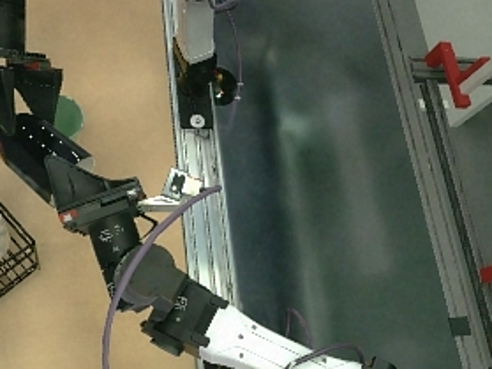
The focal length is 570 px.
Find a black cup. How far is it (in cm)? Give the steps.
Position in the image: (34, 173)
Edges: (19, 177), (61, 132)
Apparent size = √((61 − 19)² + (177 − 132)²) = 62 px
Physical size ≈ 7.7 cm
Distance from the camera = focal length × physical size / apparent size = 570 × 7.7 / 62 = 70.8 cm
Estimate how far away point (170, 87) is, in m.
1.19
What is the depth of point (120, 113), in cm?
112.9
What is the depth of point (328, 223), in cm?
115.9
